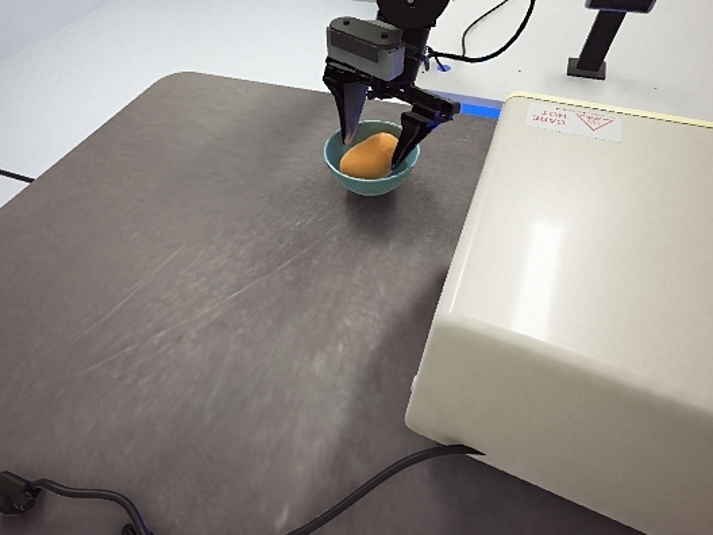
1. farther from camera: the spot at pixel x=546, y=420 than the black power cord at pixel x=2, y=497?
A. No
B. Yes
A
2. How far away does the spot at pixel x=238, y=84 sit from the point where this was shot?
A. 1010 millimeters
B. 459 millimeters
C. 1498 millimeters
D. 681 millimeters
D
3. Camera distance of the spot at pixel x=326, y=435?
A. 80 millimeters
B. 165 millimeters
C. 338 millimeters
C
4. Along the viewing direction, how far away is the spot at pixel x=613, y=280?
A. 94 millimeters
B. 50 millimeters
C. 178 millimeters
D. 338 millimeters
C
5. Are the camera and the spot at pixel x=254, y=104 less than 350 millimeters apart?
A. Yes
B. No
B
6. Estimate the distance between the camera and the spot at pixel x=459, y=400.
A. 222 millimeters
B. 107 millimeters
A
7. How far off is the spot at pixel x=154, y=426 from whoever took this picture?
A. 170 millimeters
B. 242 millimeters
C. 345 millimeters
C
